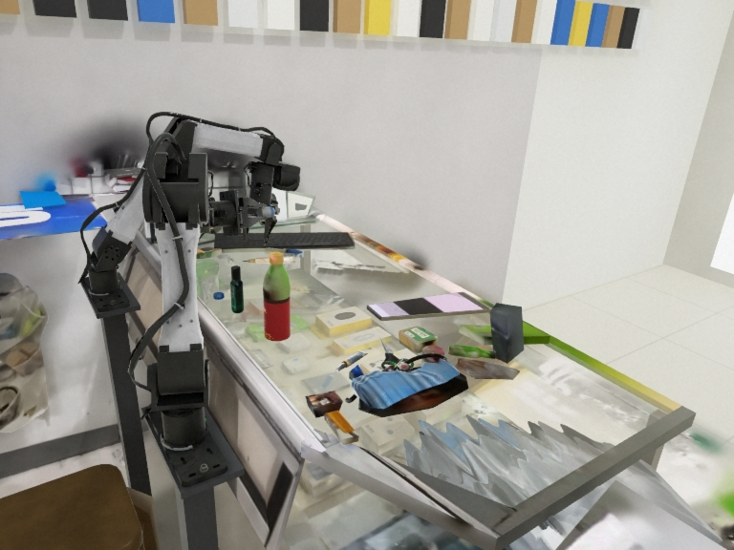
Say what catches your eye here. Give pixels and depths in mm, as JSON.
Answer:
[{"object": "tall dark box", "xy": [506, 346], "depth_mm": 1131}, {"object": "blue striped pouch", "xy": [399, 385], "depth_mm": 973}, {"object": "long flat slab", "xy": [454, 304], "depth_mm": 1364}]

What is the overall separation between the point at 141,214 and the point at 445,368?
79.3 cm

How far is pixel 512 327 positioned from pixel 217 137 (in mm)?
819

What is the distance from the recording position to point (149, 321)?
1.527 m

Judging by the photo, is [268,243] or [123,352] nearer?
[123,352]

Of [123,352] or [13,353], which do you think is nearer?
[123,352]

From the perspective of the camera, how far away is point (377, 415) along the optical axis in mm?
958

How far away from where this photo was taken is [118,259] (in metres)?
1.290

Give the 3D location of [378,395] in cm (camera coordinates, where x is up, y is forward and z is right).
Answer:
(-20.7, 94.1, 2.0)

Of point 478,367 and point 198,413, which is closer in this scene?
point 198,413

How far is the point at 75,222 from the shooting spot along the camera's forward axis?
145.0 cm

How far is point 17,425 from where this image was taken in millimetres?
1755

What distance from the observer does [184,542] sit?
3.119ft

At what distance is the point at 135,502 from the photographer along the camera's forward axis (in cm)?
132.3

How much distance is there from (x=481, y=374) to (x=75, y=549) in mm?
860

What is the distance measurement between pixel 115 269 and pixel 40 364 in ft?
2.149

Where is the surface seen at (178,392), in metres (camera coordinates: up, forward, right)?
(-0.179, 0.832, -0.286)

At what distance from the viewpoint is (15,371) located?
1.672 m
